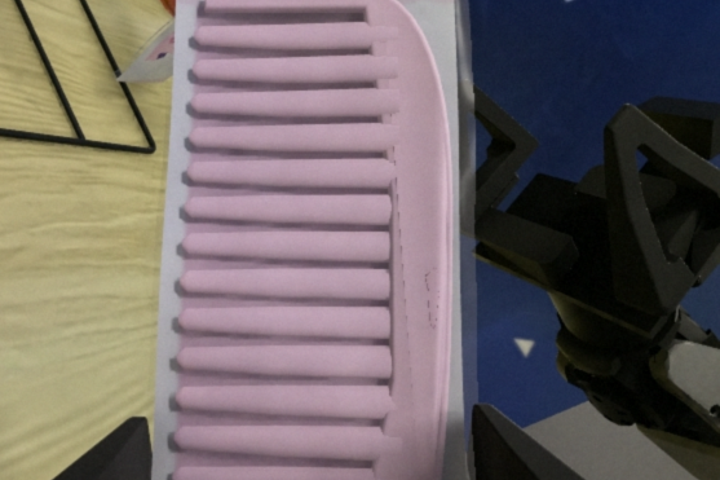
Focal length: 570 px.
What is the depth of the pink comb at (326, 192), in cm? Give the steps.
Real span ≈ 6.1 cm
Edge pixels: (158, 192), (475, 192)
Span in the image = 475 - 158 = 317 px
Distance = focal length × real span / span in the image = 570 × 6.1 / 317 = 11.0 cm
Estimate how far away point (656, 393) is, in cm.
32.4
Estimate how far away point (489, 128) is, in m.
0.304
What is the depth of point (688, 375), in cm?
31.1
